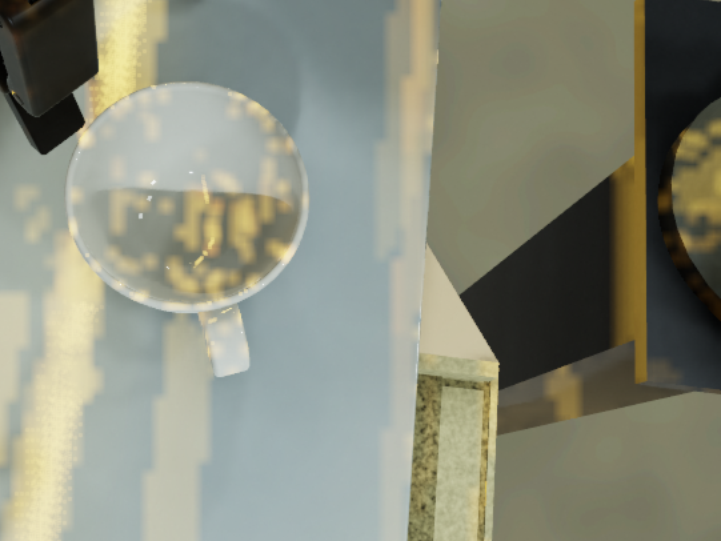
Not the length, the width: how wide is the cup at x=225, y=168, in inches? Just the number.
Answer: 4.2
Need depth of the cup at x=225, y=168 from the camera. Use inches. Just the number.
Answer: 16.6
